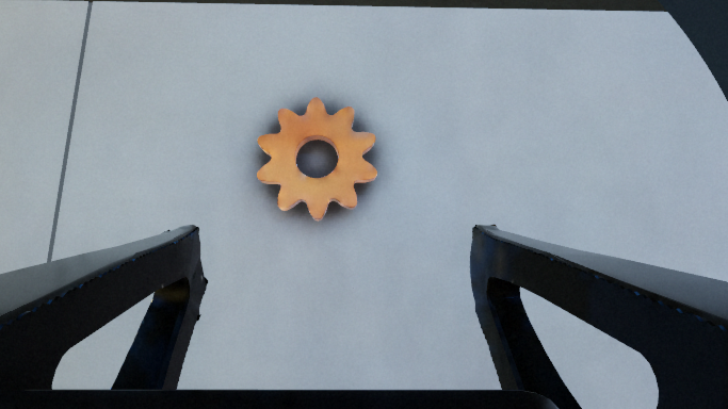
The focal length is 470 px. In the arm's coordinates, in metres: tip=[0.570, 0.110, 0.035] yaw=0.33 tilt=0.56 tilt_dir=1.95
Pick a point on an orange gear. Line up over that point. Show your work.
Orange gear: pixel (342, 175)
Spot straight below the gripper: (334, 254)
Error right in the image: about 0.004 m
Error up in the image: about 0.034 m
Image right, in the arm's axes = (cos(yaw), sin(yaw)) = (cos(0.33), sin(0.33)) = (0.946, 0.324)
Image up, in the arm's axes = (-sin(yaw), cos(yaw)) = (-0.324, 0.946)
Move = error right * image right + error up * image up = 0.004 * (0.946, 0.324) + 0.034 * (-0.324, 0.946) = (-0.007, 0.033) m
Target = tip + move = (0.570, 0.110) + (-0.007, 0.033) = (0.563, 0.143) m
Length of the move = sqrt((-0.007)^2 + 0.033^2) = 0.034 m
Lined up before the move (within 0.02 m)? 0.034 >= 0.02, so no
